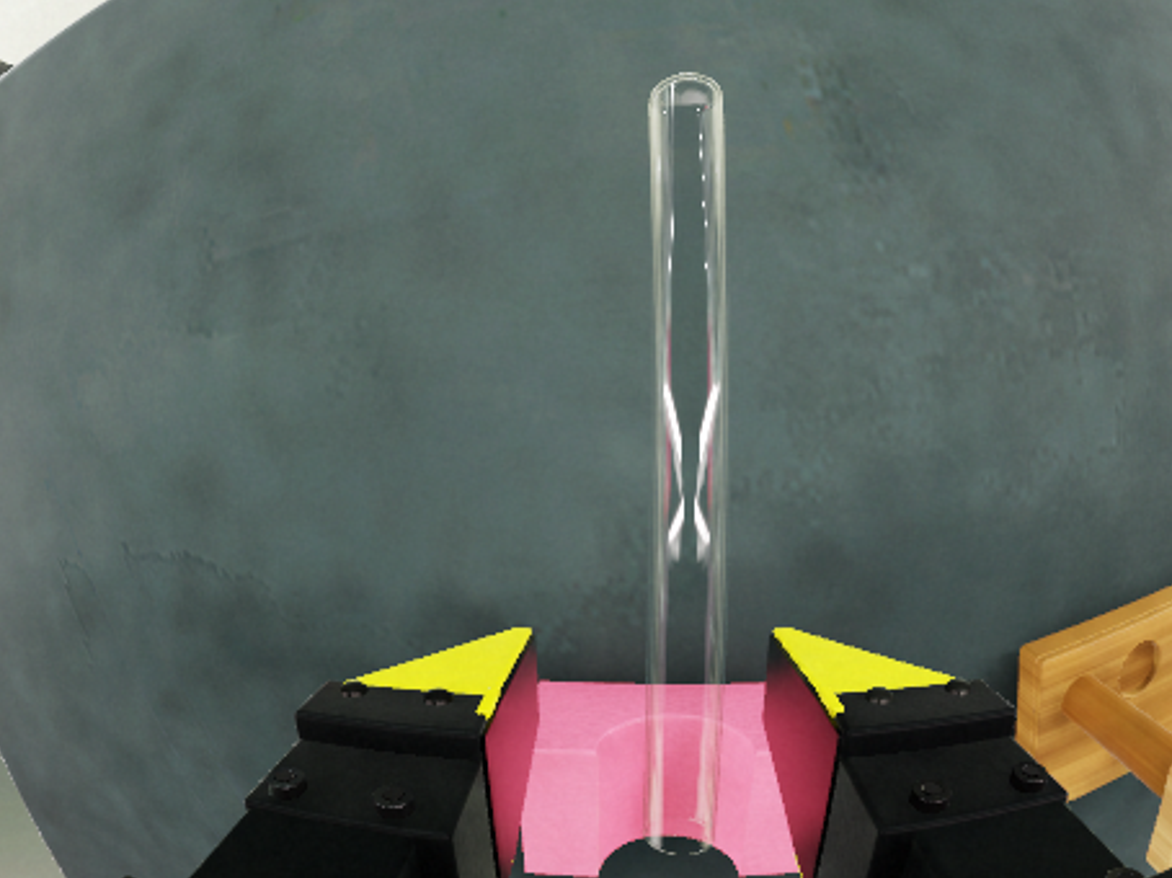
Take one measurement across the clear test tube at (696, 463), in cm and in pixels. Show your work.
True size ≈ 1.9 cm
Endpoints: (648, 463), (730, 464)
Size in the image = √((730 - 648)² + (464 - 463)²) = 82 px
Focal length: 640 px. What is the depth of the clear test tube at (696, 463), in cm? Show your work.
Distance from the camera = focal length × true size / size in the image = 640 × 1.9 / 82 = 14.8 cm
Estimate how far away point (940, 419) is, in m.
0.17
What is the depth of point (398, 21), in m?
0.15
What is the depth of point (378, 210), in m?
0.16
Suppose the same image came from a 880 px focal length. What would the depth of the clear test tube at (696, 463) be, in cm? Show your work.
Distance from the camera = focal length × true size / size in the image = 880 × 1.9 / 82 = 20.4 cm
